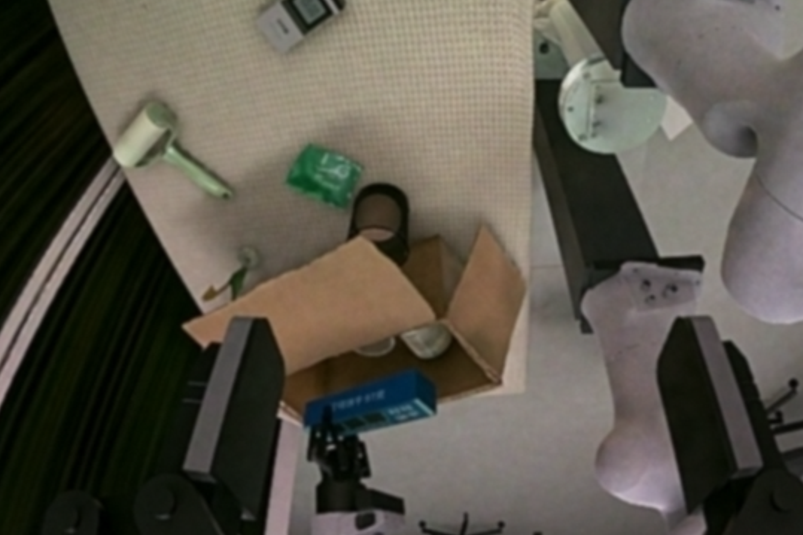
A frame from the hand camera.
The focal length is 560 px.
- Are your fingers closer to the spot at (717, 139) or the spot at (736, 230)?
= spot at (736, 230)
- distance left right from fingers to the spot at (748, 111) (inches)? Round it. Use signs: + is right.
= 9
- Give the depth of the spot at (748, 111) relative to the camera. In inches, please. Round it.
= 15
